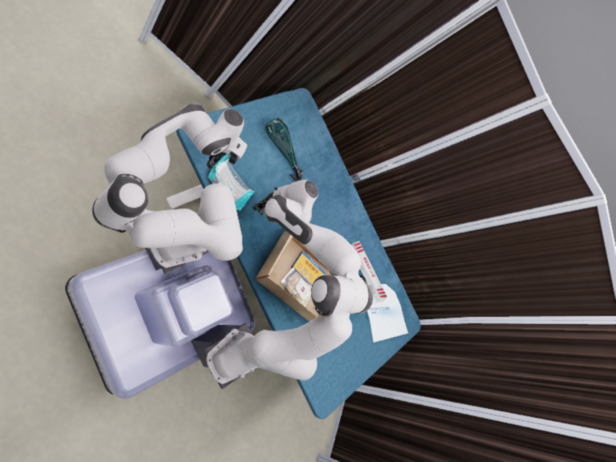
- Find the distance between the surface at 612,310 and the yellow snack box seen at 305,264. Answer in feet. A rough figure will do.
= 4
- Find the distance between the surface at 431,310 and the green spray bottle seen at 279,133. Answer in feet. A rough figure will do.
= 4
- Find the distance between the surface at 163,26 and the surface at 131,345. Answer in feet. A rough figure will do.
= 6
- Find the distance between the surface at 518,50 and the surface at 577,437. Answer in feet. A rough figure will do.
= 5
